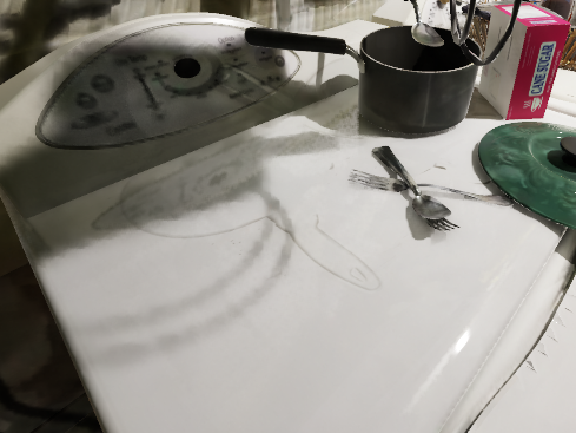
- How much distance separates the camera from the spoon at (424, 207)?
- 14.7 inches
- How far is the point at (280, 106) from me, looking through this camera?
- 22.7 inches
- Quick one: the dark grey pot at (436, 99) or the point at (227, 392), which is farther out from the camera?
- The dark grey pot at (436, 99)
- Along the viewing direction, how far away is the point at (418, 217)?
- 14.6 inches
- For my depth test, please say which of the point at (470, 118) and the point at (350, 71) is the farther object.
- The point at (350, 71)
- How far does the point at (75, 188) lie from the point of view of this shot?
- 18.5 inches
